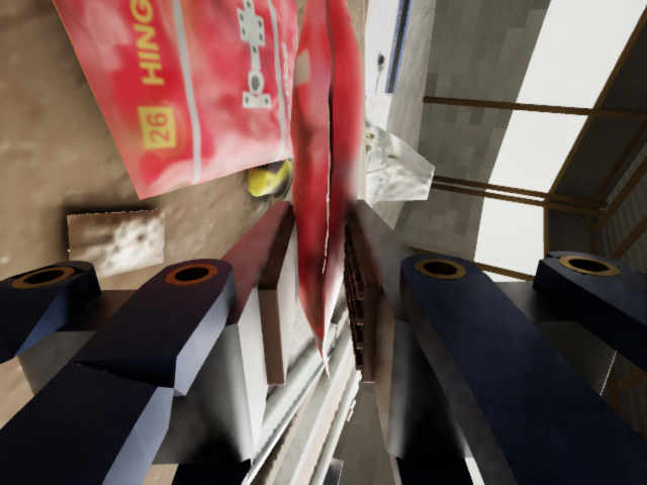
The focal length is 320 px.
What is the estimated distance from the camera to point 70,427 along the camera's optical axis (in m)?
0.02

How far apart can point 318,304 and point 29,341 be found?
5.9cm

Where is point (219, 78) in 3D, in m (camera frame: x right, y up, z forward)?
(-0.049, 0.078, 0.151)

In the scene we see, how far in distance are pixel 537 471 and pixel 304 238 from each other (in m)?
0.07

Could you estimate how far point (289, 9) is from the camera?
0.21 metres

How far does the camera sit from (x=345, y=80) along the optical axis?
65mm

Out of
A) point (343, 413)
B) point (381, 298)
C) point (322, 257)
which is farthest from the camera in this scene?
point (343, 413)

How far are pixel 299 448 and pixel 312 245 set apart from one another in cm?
45.6

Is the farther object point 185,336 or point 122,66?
point 122,66

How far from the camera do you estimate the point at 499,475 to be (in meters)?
0.02

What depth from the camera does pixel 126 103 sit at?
0.414 feet

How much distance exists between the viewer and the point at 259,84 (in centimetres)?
17.7

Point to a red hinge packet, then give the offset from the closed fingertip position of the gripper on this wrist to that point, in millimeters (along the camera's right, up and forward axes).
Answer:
(325, 79), offset (1, 31, -36)

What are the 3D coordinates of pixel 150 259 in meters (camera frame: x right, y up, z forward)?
(-0.091, -0.009, 0.167)

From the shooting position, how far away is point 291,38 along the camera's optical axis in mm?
212

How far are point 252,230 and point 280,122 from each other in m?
0.15

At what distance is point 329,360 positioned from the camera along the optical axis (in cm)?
52.4

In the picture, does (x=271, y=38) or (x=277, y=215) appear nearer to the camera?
(x=277, y=215)
